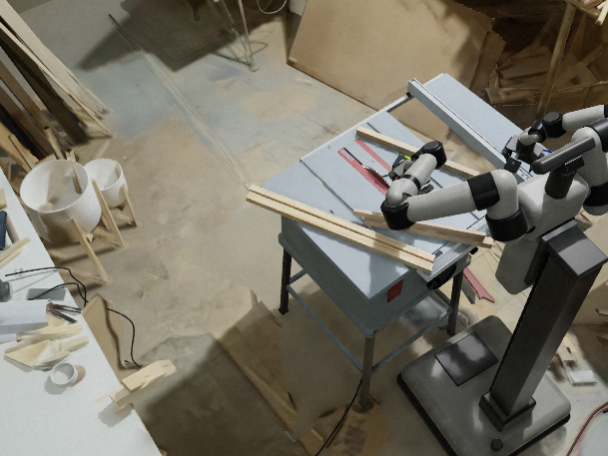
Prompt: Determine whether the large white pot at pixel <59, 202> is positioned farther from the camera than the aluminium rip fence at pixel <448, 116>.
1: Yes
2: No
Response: 1

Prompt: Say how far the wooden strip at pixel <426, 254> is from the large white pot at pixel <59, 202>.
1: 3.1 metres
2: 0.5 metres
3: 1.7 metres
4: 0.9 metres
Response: 3

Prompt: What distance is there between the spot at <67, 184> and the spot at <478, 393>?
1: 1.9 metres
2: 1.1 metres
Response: 1

